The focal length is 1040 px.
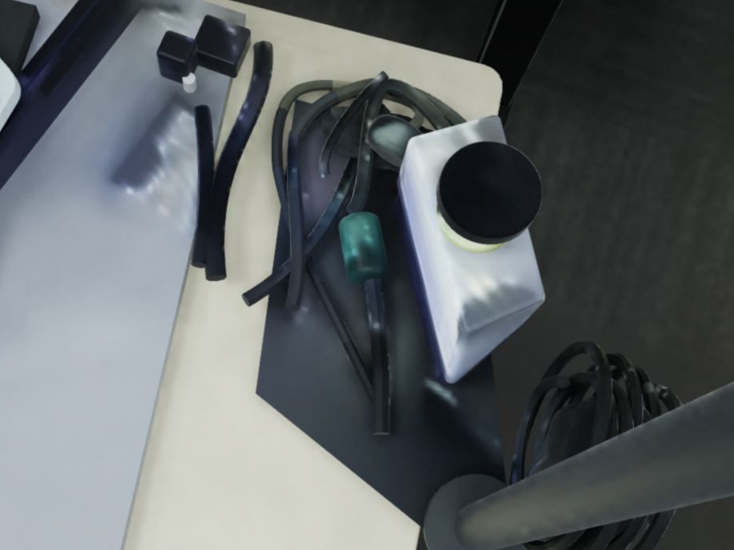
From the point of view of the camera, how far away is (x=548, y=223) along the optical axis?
1.52 m

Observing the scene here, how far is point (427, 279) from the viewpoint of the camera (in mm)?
574

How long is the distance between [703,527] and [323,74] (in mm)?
1003

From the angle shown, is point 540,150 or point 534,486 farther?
point 540,150

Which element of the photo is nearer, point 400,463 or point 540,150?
point 400,463

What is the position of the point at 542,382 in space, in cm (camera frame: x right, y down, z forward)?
(9.9, 6.1, 58.9)

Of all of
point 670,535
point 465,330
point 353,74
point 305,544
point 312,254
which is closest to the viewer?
point 465,330

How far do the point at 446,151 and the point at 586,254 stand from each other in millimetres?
993

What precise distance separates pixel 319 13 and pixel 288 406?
1103 millimetres

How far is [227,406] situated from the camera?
0.59 meters

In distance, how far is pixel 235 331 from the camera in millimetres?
609

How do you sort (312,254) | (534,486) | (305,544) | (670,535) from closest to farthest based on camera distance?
(534,486) → (305,544) → (312,254) → (670,535)

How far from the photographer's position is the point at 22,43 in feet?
1.95

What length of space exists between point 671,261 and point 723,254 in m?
0.08

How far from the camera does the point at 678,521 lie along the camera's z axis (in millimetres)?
1410

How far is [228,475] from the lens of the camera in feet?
1.91

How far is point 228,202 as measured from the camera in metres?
0.63

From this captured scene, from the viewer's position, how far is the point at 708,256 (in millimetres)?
1533

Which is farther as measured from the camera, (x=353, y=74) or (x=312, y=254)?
(x=353, y=74)

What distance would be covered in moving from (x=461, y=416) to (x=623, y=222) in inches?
39.24

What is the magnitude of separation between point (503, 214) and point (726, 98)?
1.23m

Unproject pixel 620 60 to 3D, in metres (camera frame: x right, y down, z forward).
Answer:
(0.389, -0.330, 1.619)

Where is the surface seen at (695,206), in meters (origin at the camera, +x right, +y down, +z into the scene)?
(0.484, -0.100, 1.556)
